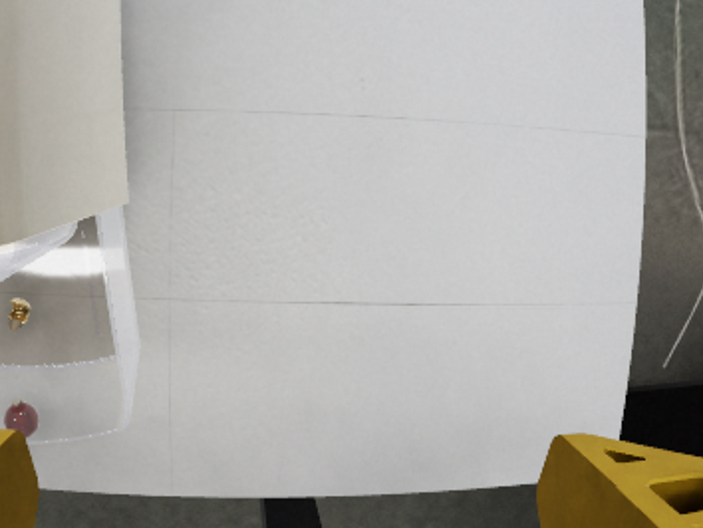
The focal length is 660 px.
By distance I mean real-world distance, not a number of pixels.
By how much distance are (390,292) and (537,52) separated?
0.145 meters

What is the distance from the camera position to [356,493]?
1.110ft

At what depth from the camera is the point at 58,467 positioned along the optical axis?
309 millimetres

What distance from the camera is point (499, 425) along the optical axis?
1.137 ft

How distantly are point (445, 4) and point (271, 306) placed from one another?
0.173m

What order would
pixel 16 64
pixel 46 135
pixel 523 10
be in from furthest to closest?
pixel 523 10, pixel 46 135, pixel 16 64

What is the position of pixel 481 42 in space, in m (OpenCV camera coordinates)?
(0.067, -0.110, 0.315)

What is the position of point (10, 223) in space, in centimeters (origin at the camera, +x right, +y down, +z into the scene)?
(-6.9, -0.8, 12.1)

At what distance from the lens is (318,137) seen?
1.011 feet

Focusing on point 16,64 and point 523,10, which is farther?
point 523,10

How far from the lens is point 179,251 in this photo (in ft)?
0.999

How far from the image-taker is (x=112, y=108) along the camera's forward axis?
0.239 metres

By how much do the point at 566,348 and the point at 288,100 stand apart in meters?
0.197

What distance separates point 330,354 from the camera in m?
0.324

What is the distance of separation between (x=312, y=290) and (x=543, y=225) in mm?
124

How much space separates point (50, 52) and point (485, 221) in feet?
0.761

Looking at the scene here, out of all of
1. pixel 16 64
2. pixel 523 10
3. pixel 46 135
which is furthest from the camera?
pixel 523 10

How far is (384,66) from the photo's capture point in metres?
0.308

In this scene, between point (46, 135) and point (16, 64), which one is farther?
point (46, 135)

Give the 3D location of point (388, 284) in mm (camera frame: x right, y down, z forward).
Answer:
(18, 10, 324)

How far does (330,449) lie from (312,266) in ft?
0.316

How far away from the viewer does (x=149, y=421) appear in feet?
1.030
